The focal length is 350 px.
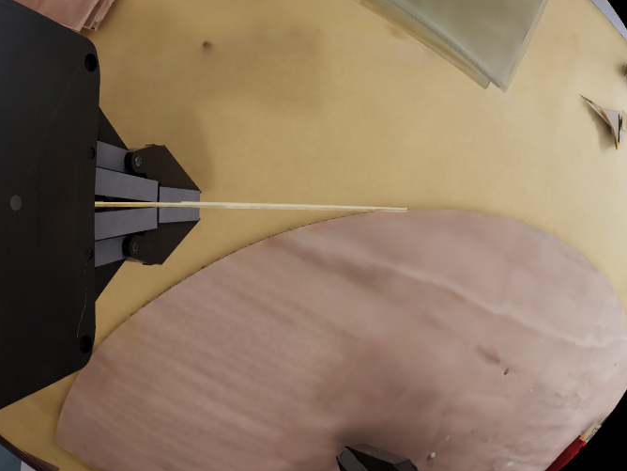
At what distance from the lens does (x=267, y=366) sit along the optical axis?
0.225 m

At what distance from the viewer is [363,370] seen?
9.20 inches

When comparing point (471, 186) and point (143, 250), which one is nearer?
point (143, 250)

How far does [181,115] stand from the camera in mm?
209

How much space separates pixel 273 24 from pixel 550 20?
25.4cm

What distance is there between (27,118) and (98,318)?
0.674 feet

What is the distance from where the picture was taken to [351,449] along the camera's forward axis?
0.213 metres

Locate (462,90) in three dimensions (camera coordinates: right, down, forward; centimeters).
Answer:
(10.9, -10.5, 22.8)

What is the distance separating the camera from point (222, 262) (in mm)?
216

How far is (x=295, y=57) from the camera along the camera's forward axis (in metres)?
0.213

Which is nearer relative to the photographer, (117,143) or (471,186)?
(117,143)

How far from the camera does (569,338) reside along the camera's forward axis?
256 mm

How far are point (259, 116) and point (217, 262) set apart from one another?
0.096m

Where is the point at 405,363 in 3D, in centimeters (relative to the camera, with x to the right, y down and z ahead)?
(6.6, 9.1, 23.7)

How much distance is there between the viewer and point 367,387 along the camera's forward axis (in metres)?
0.235

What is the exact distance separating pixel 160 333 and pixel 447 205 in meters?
0.214
